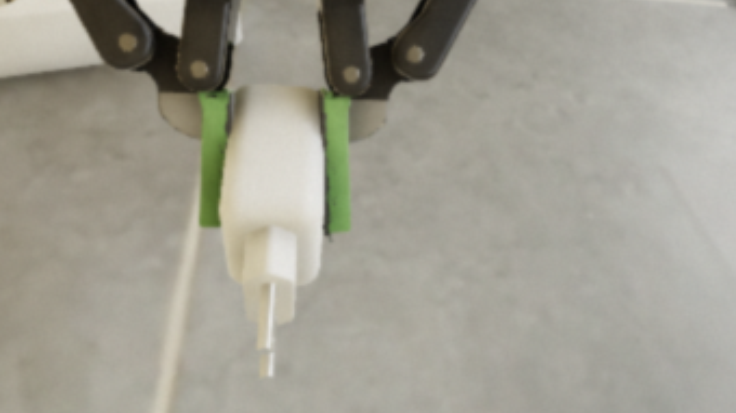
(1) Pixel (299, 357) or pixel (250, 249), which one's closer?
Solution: Pixel (250, 249) sits closer.
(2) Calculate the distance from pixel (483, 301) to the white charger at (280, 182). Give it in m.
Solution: approx 0.153 m
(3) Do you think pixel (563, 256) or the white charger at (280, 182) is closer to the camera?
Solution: The closer one is the white charger at (280, 182).
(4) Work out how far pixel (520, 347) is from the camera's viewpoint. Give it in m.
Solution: Somewhere near 0.283 m.
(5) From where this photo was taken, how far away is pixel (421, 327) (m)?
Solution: Somewhere near 0.284 m.
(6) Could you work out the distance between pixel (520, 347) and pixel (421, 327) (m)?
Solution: Looks like 0.045 m.
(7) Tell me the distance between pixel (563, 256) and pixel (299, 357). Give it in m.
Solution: Around 0.136 m.
